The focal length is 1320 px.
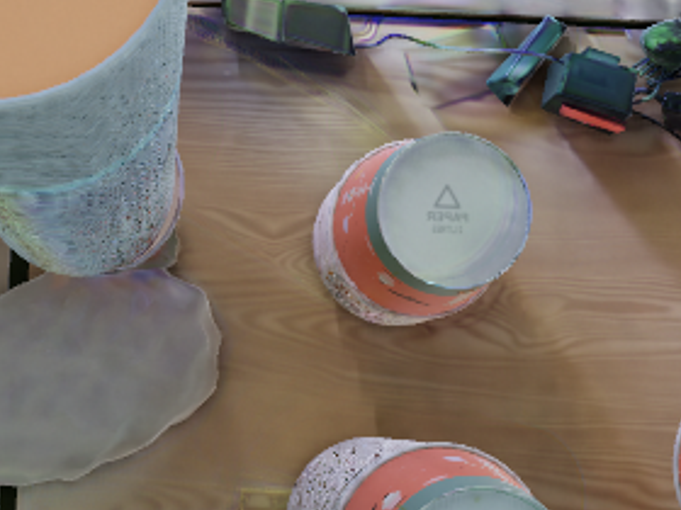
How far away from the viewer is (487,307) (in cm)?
133.8

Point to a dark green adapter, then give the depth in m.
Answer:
(290, 30), 1.299 m

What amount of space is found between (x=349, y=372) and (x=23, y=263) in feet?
1.112

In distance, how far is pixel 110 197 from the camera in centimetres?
78.5

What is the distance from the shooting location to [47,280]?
4.068ft

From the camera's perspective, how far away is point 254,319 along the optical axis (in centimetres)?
130.4

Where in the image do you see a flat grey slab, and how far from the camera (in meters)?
(88,367), 1.207 meters

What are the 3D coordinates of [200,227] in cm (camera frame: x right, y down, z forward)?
(-13.9, -2.8, 130.7)

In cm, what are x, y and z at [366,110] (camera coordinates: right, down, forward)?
(2.6, -14.8, 134.4)

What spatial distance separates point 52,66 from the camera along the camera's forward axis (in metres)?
0.507

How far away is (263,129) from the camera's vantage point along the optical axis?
4.354 feet

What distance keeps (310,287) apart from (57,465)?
29.9 cm

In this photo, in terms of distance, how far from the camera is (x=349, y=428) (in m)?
1.305

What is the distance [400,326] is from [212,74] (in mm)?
317

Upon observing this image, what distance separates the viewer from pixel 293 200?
132.3 cm

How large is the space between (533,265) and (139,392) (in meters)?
0.419
